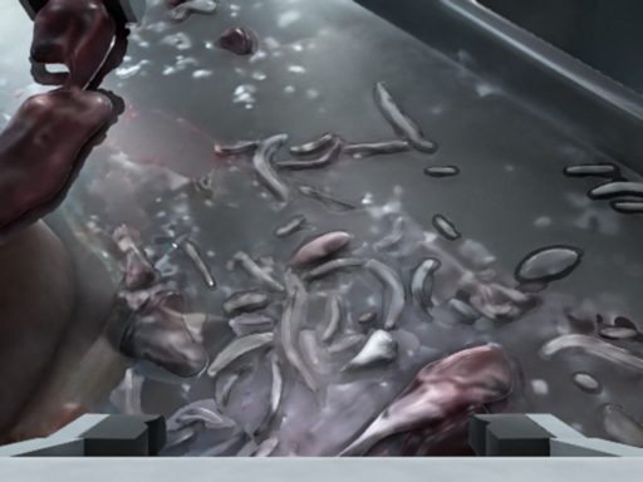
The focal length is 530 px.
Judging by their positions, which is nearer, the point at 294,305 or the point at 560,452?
the point at 560,452

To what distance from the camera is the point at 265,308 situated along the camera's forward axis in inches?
14.71

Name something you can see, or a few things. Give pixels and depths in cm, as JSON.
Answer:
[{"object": "fish scrap shred", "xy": [338, 207], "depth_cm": 40.7}, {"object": "red guts", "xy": [53, 137], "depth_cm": 24.1}, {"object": "long pink trimming", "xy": [465, 367], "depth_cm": 32.8}]

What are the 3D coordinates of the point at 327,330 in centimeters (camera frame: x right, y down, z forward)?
(0.4, 6.1, 35.9)

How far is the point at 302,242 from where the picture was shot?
1.300 ft

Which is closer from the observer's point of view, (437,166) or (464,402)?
(464,402)

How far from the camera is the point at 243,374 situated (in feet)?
1.16

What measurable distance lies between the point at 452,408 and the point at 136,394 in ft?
0.67

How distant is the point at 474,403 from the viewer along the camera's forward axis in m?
0.32

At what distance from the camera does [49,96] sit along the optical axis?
0.843 feet

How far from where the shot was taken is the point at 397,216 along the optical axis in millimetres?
399

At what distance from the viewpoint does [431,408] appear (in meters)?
0.32

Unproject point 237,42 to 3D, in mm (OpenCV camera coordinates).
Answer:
(-78, -185, 494)

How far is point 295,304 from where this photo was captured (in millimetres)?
373

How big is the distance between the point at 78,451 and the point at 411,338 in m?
0.29

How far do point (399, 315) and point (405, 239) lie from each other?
0.195 ft

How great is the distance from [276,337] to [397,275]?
0.10 m

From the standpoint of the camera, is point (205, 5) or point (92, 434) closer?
point (92, 434)
